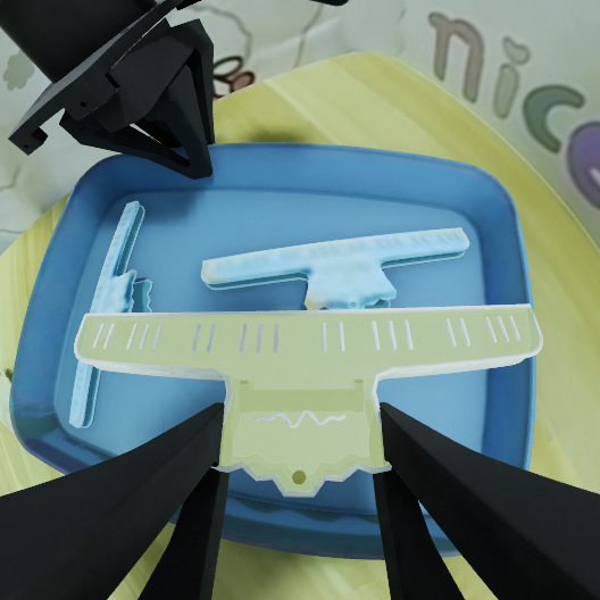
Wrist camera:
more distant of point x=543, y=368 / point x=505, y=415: point x=543, y=368
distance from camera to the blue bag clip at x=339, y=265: 14.9 centimeters
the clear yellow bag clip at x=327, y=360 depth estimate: 7.5 centimeters
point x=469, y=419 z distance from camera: 13.0 centimeters
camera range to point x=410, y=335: 7.7 centimeters
